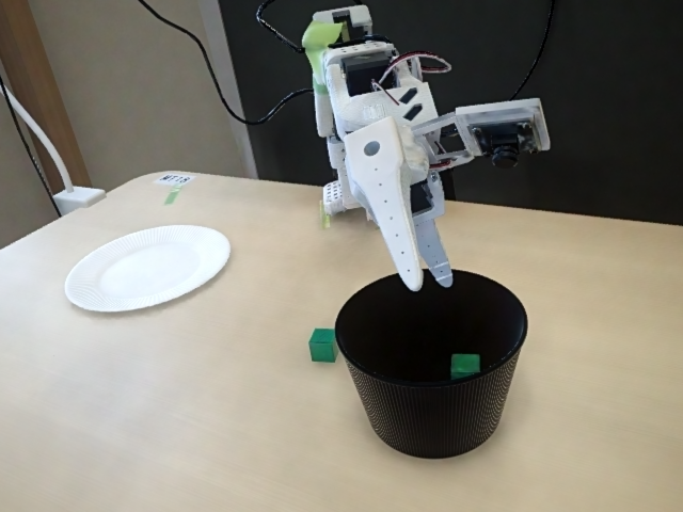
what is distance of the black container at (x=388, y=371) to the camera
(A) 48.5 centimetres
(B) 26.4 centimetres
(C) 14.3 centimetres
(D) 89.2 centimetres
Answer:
A
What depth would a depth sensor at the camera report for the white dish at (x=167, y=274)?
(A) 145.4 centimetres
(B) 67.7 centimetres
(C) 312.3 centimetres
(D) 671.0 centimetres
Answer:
B
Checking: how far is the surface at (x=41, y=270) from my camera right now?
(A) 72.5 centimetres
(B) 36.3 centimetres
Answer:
A
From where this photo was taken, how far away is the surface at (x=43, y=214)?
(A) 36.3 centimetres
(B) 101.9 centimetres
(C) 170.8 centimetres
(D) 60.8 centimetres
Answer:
C
